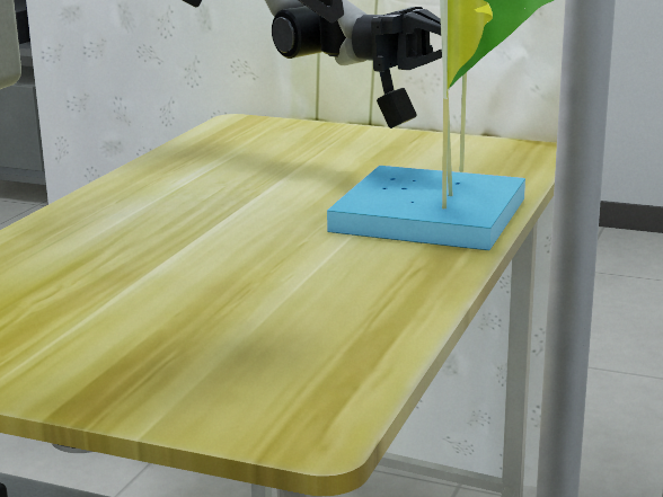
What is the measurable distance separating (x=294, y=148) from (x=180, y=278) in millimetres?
528

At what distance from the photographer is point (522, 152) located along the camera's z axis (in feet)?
5.572

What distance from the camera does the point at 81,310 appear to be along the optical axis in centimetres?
118.3

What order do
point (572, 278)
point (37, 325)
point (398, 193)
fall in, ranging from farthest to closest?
point (398, 193)
point (37, 325)
point (572, 278)

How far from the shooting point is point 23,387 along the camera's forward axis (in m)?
1.024

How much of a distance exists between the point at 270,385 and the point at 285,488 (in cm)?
14.3

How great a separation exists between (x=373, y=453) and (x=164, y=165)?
85.3 cm

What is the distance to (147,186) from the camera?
157.7cm

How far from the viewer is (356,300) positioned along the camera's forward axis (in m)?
1.196

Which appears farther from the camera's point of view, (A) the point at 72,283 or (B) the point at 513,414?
(B) the point at 513,414

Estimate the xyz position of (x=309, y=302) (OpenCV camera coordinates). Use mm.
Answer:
(-22, 55, 1192)

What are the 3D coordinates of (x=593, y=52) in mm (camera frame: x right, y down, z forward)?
(122, -91, 550)

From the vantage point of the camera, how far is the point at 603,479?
88.36 inches

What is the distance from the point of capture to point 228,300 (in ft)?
3.942

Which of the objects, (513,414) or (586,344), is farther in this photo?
(513,414)

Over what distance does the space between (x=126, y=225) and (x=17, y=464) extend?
3.549ft

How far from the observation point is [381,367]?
1.049 m
